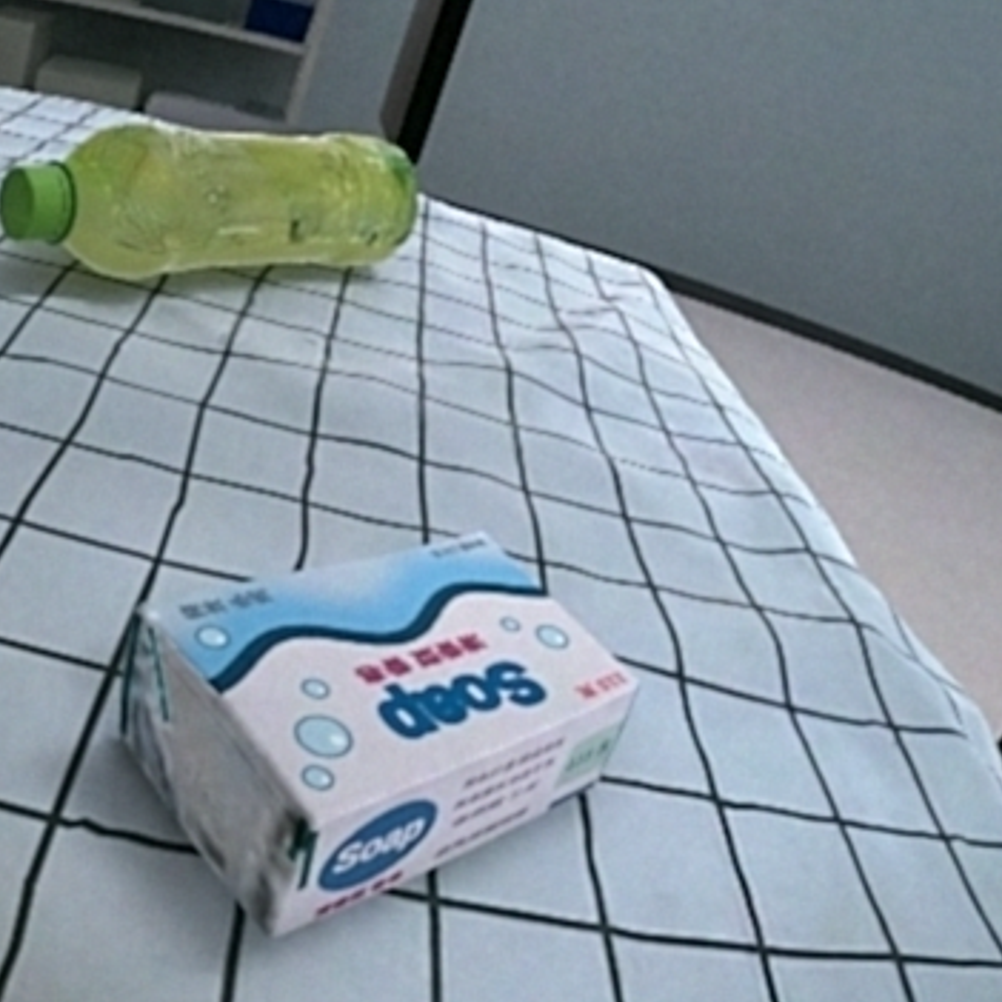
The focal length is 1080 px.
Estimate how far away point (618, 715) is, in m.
0.236
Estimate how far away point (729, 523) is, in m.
0.403
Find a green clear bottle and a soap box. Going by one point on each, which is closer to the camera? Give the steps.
Green clear bottle: pixel (332, 192), depth: about 46.6 cm
Soap box: pixel (332, 775), depth: about 18.0 cm
Comparison: 18.0 < 46.6
Closer: soap box
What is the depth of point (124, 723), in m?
0.215
